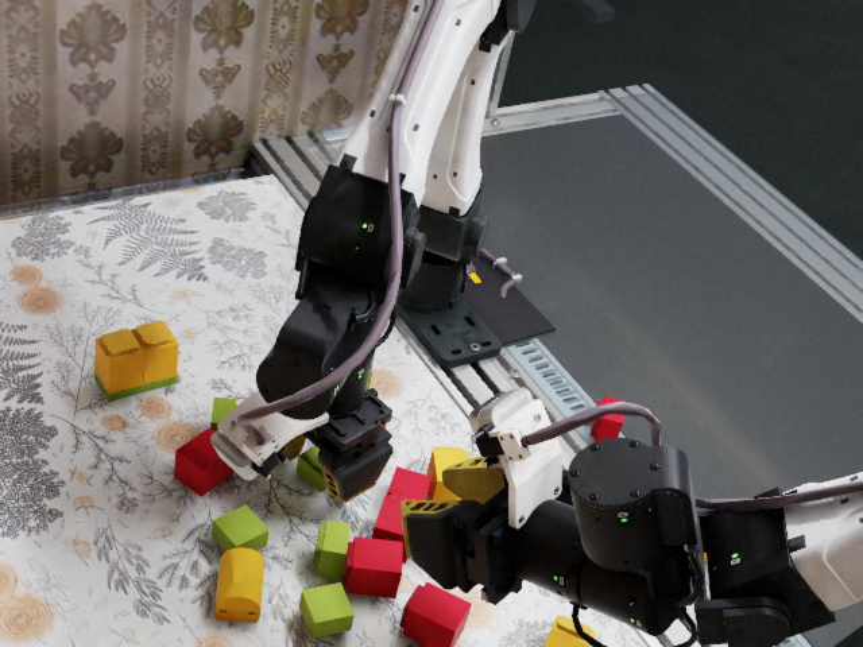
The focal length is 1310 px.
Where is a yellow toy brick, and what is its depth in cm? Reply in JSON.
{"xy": [115, 348], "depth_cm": 111.0}
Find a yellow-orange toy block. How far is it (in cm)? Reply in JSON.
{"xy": [236, 576], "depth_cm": 97.3}
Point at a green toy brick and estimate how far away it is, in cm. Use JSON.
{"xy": [317, 612], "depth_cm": 97.1}
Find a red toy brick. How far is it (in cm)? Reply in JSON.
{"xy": [424, 623], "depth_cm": 98.1}
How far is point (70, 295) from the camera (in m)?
1.233
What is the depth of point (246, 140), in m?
1.489
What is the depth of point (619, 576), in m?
0.804
